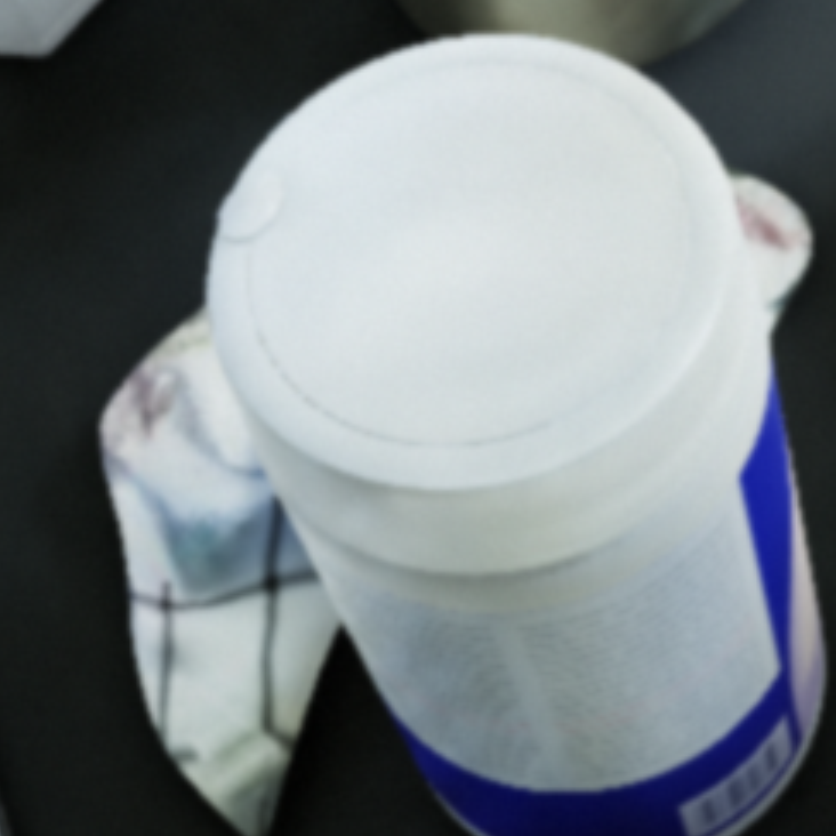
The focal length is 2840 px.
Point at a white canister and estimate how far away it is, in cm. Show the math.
Pixel: (700, 676)
Opposite edges: (384, 697), (808, 554)
Size in the image = √((808 - 384)² + (697 - 554)²) = 447 px
Real size ≈ 10.0 cm
Depth = focal length · real size / size in the image = 2840 · 10.0 / 447 = 63.5 cm
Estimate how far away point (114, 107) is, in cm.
85.4
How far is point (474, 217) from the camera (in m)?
0.551
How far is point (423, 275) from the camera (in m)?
0.546
